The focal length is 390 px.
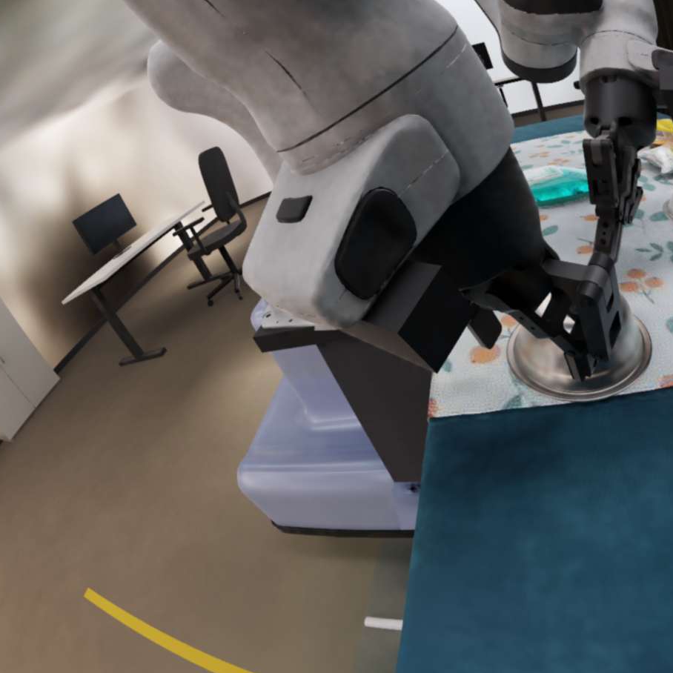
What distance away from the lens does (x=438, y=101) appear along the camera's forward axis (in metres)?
0.101

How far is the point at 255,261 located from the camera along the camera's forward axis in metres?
0.144

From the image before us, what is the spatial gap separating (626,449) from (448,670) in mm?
176

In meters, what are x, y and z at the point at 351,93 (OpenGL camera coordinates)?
(0.004, 0.069, -0.097)

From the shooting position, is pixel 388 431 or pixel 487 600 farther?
pixel 388 431

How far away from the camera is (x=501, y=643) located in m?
0.151

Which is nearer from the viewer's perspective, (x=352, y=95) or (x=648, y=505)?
(x=352, y=95)

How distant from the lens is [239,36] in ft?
0.282

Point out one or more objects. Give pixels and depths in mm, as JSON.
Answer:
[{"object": "white peanut snack bag", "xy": [659, 156], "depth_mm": 439}]

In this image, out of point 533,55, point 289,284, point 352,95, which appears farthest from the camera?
point 533,55

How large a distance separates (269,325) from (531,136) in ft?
3.010

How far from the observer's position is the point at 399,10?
8.6 cm

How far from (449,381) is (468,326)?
0.255ft

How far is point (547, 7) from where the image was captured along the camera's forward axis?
237mm

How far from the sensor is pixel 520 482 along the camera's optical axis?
226 millimetres

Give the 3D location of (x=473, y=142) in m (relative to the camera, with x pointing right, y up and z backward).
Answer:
(0.044, 0.063, -0.112)

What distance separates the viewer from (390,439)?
0.575 m

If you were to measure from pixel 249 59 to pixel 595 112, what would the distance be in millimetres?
324
